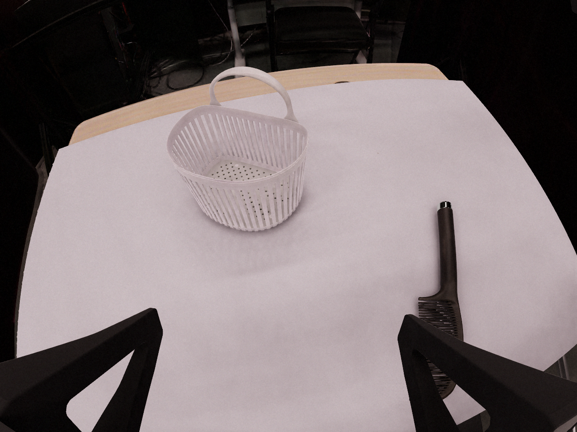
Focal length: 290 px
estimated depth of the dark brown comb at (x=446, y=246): 0.268 metres
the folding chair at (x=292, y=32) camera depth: 0.984 metres
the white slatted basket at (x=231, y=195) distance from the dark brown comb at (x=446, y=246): 0.224 metres
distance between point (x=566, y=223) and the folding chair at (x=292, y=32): 1.365 metres
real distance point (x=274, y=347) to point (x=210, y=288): 0.088 metres
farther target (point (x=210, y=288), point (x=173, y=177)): Point (x=173, y=177)
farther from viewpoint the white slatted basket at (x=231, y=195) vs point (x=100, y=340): The white slatted basket at (x=231, y=195)
